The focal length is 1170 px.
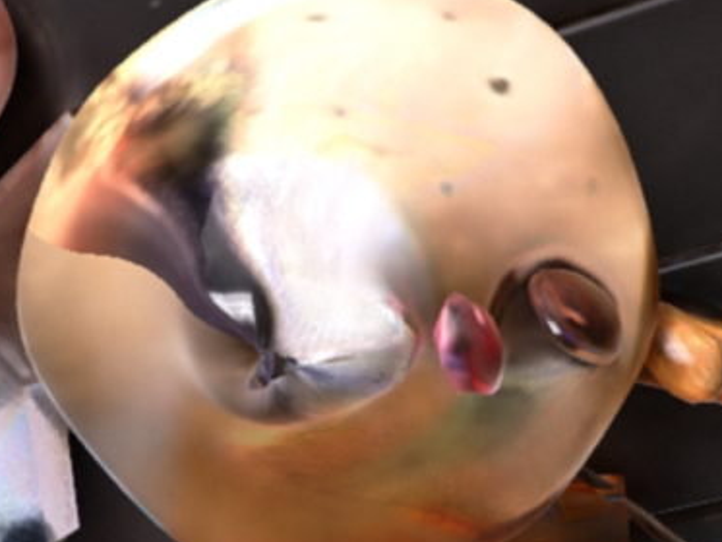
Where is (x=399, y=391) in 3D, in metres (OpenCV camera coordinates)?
(0.006, 0.017, 0.168)

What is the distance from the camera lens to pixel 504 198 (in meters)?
0.183

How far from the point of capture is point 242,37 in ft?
0.650

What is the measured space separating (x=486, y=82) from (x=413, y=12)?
1.8cm

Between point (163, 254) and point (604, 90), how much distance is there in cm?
14.2

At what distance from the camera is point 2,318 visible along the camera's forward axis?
0.954ft

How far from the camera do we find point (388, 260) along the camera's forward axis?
6.10 inches

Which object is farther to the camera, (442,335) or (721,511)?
(721,511)

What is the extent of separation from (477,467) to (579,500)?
0.219ft

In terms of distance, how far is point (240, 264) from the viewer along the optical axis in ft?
0.468

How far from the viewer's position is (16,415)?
28.2 centimetres

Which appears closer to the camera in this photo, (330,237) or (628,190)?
(330,237)

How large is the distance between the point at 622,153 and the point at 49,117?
15.5 cm

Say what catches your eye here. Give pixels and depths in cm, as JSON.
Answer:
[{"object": "glossy cream teardrop ornament", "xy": [357, 221], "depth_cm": 15.7}]

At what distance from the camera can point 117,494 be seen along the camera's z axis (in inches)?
11.80

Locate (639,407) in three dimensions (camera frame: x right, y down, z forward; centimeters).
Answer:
(6.5, 3.2, 27.2)

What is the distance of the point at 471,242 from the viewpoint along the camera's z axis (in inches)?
6.90

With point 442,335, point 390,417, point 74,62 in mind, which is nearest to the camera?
point 442,335
